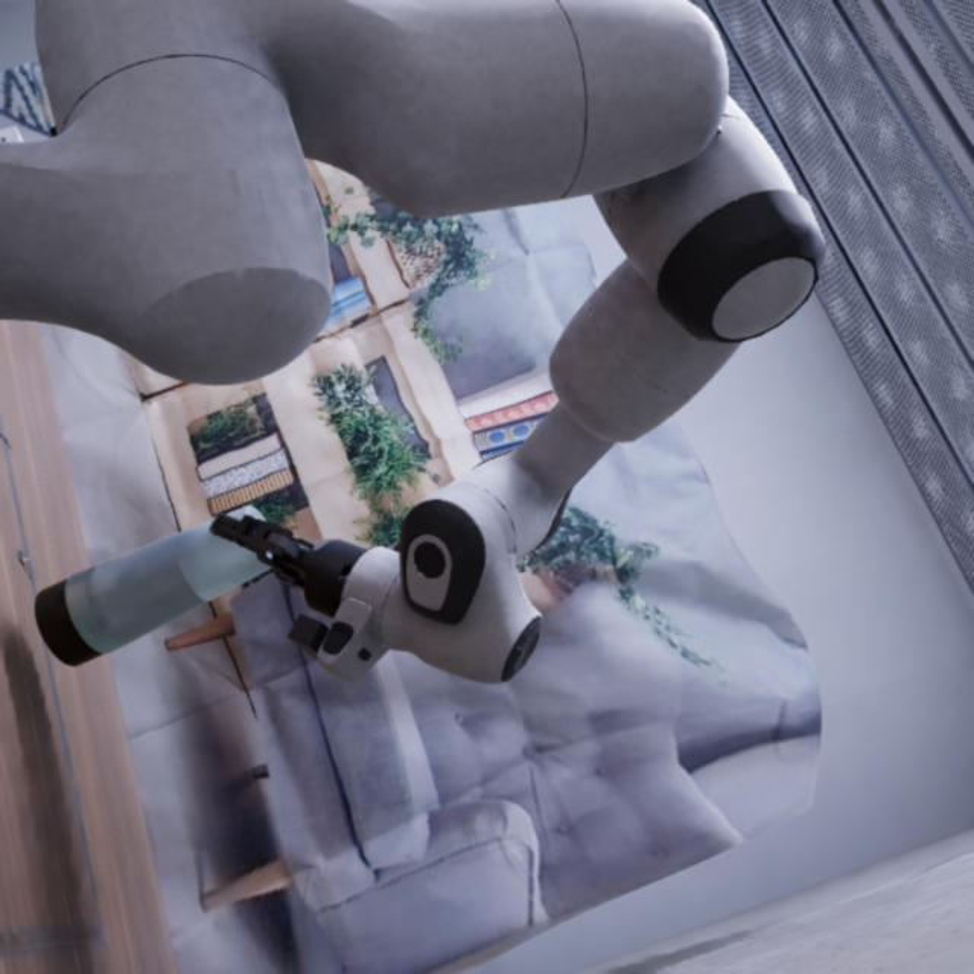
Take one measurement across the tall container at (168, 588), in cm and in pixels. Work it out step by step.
Physical size ~ 8.1 cm
Edge pixels: (146, 544), (182, 616)
Size in the image = sqrt((182 - 146)**2 + (616 - 544)**2) = 80 px
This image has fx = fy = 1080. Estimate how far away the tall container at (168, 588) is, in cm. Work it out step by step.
Depth = focal length * physical size / size in the image = 1080 * 8.1 / 80 = 109.3 cm
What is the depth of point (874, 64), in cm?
203.9
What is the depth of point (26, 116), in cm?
184.9
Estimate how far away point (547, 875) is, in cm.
138.0
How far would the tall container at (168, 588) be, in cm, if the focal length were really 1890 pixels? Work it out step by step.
Depth = focal length * physical size / size in the image = 1890 * 8.1 / 80 = 191.4 cm
